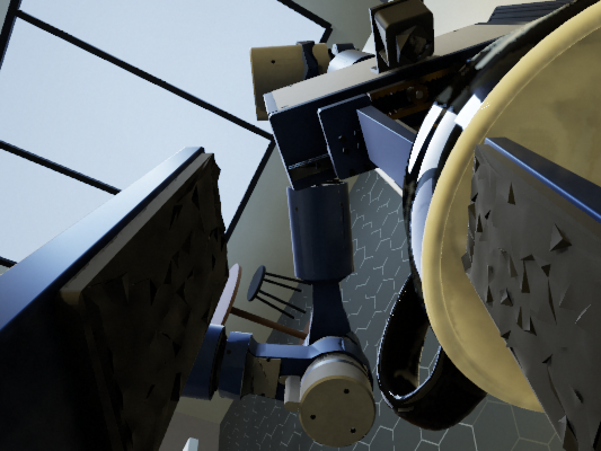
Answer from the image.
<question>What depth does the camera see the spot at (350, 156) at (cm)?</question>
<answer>24.2 centimetres.</answer>
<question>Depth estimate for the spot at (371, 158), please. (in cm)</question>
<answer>23.9 centimetres.</answer>
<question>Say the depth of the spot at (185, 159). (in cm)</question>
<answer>7.8 centimetres.</answer>
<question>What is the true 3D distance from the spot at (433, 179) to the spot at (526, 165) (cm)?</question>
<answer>3.1 centimetres.</answer>
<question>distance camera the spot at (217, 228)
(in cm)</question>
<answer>8.5 centimetres.</answer>
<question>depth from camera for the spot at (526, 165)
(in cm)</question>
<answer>6.6 centimetres.</answer>
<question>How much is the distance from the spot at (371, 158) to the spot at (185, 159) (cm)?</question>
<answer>17.1 centimetres.</answer>
